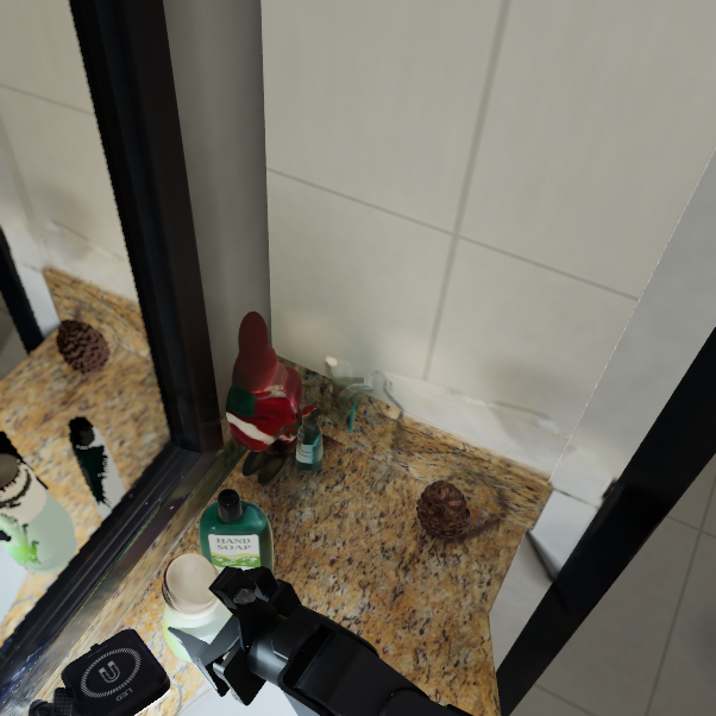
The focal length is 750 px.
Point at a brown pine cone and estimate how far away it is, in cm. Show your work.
Pixel: (441, 510)
Edges: (431, 483), (452, 536)
Apparent span = sqrt((452 - 431)^2 + (536 - 483)^2) = 57 px
Actual span ≈ 6.7 cm
Distance from the camera = focal length * actual span / apparent span = 750 * 6.7 / 57 = 88.2 cm
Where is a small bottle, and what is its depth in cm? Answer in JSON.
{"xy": [306, 434], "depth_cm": 92.7}
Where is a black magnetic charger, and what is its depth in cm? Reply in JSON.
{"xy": [126, 686], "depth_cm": 58.4}
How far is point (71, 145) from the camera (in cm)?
49.9
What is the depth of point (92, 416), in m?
0.650
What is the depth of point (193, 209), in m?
0.673
